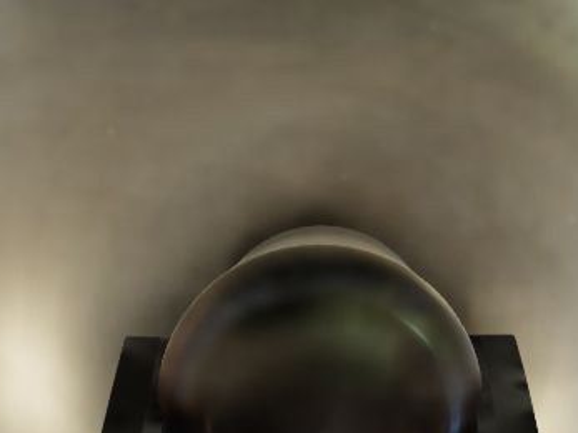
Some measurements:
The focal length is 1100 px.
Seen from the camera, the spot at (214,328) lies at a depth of 13.2 cm.
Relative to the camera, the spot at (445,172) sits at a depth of 16.2 cm.
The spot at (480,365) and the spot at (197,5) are 6.6 cm apart.
